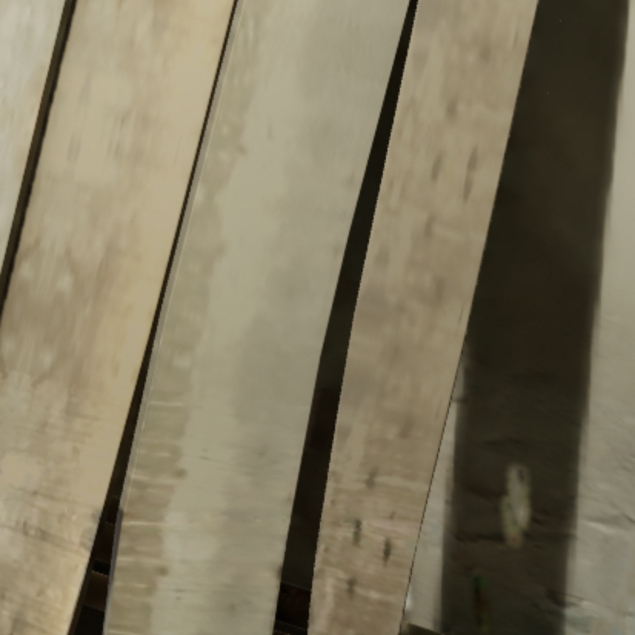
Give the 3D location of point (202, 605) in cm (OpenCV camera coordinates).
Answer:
(-7.7, 19.2, 244.9)

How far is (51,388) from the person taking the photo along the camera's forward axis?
95.15 inches

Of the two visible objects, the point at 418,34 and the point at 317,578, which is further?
the point at 317,578

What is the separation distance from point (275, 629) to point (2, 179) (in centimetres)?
45.2

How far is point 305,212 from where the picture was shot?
2.388 meters

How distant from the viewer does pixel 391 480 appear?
95.40 inches

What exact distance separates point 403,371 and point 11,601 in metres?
0.307

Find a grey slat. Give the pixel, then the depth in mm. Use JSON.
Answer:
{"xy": [283, 185], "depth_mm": 2379}

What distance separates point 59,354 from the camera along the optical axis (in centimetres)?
241.2

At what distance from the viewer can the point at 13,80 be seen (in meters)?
2.369

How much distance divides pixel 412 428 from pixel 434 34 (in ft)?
0.893

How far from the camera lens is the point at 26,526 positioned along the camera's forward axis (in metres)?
2.436

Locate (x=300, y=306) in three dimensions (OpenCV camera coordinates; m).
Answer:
(-0.011, -0.007, 2.406)

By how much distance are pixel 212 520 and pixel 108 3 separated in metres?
0.350

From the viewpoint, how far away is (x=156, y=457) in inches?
94.92

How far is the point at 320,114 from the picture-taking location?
237.1 centimetres
